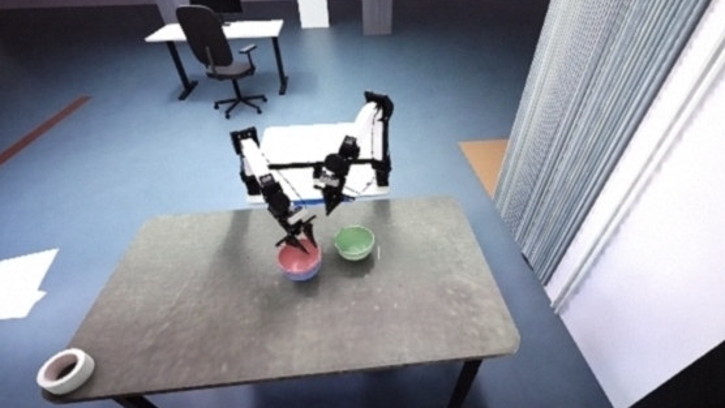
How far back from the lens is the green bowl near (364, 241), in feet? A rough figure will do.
about 4 ft
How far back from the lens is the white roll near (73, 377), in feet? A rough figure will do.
about 3 ft
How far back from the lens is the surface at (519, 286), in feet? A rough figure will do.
about 7 ft
